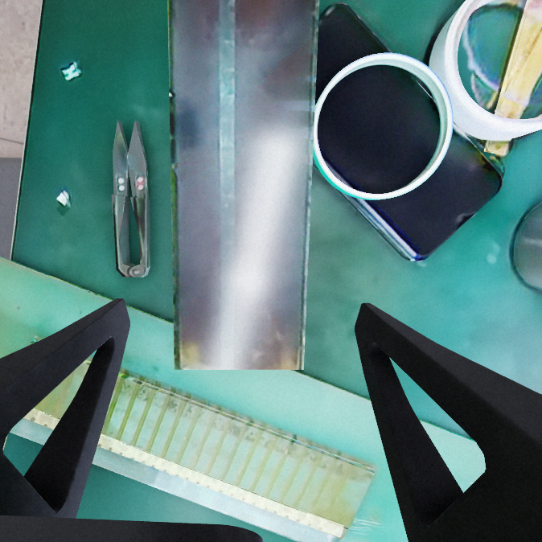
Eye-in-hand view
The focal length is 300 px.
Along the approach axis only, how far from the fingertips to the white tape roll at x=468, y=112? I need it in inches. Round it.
About 4 inches, forward only.

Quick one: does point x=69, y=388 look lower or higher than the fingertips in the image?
In the image, point x=69, y=388 appears lower than the fingertips.

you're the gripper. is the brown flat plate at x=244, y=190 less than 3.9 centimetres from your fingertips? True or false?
false

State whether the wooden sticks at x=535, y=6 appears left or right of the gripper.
Right, that's it.

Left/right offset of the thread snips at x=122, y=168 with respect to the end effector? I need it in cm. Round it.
Around 8 centimetres left.

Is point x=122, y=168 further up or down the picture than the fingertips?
Point x=122, y=168 is further up in the picture.

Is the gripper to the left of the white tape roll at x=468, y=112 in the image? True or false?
true

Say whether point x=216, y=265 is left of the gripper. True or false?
true

